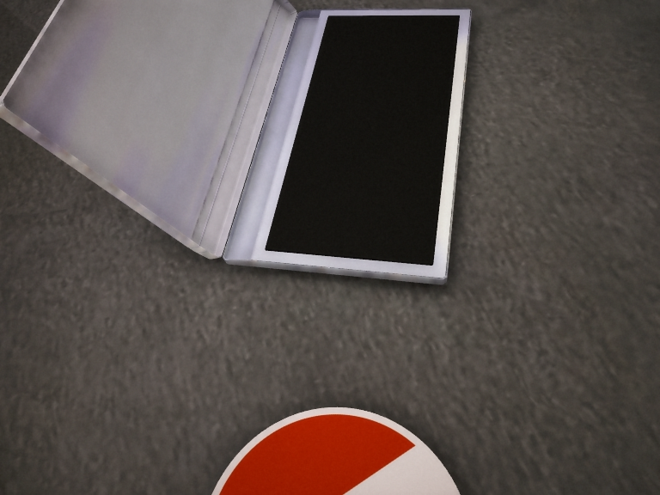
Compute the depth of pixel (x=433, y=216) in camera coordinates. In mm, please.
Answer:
280 mm
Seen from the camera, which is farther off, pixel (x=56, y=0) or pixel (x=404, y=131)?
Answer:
Pixel (x=56, y=0)
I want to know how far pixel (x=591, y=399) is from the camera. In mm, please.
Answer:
235 mm
